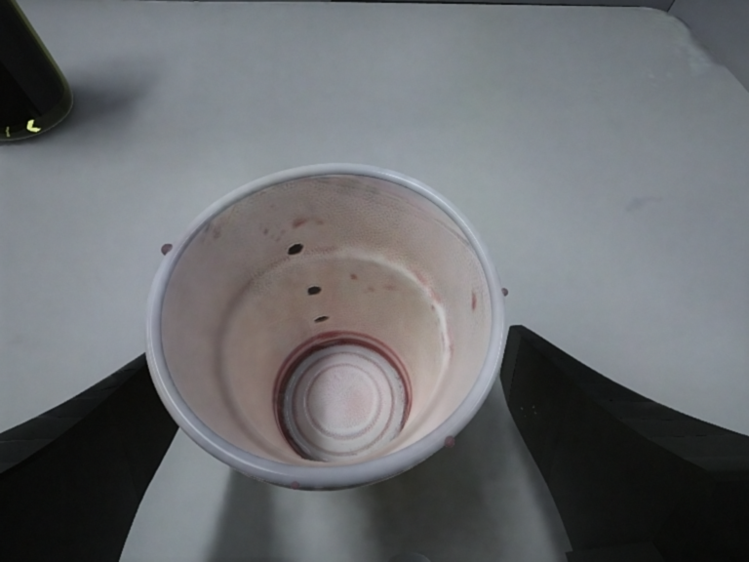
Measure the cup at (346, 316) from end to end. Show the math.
True size: about 7.0 cm
Edges: (162, 401), (489, 251)
Size in pixels = sqrt((489 - 162)^2 + (401 - 251)^2) = 360 px
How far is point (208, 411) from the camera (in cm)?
7.9
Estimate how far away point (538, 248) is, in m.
0.204
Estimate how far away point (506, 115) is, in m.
0.260
